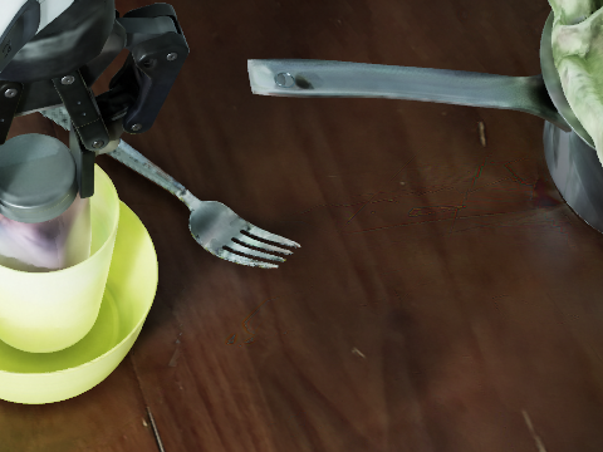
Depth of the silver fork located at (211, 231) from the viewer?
About 1.40 m

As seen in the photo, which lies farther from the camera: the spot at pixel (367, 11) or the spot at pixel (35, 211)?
The spot at pixel (367, 11)

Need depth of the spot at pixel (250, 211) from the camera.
About 1.41 m

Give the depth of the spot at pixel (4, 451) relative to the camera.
About 1.32 m

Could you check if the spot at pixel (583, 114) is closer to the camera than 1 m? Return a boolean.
False

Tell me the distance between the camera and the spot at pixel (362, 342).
About 1.37 m

